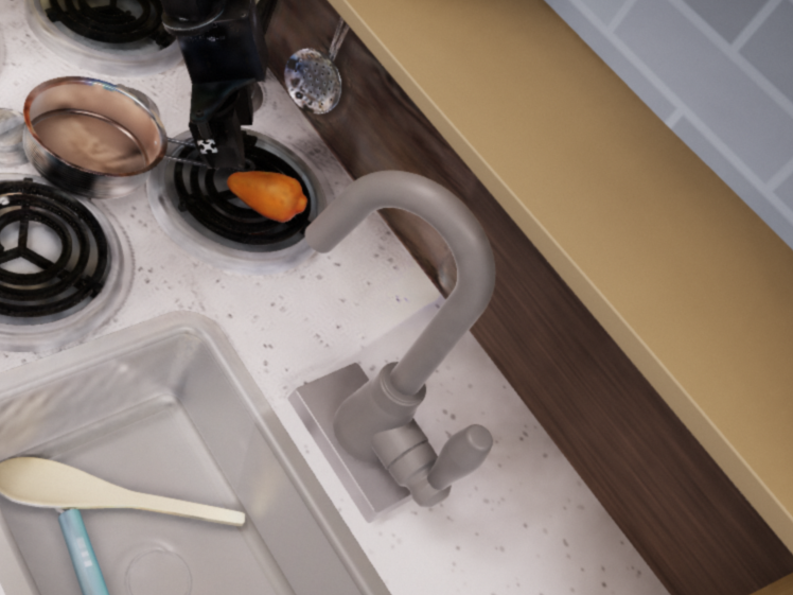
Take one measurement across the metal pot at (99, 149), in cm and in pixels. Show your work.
Real size ≈ 10.2 cm
Edge pixels: (23, 137), (172, 137)
Size in pixels = 172 − 23 = 149 px
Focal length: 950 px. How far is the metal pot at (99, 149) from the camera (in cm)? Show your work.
Distance from the camera = focal length × real size ÷ size in pixels = 950 × 10.2 ÷ 149 = 65.0 cm
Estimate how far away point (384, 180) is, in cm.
46.7
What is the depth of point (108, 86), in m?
0.672
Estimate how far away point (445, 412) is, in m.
0.631
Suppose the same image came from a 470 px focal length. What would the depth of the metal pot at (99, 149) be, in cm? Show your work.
Distance from the camera = focal length × real size ÷ size in pixels = 470 × 10.2 ÷ 149 = 32.2 cm
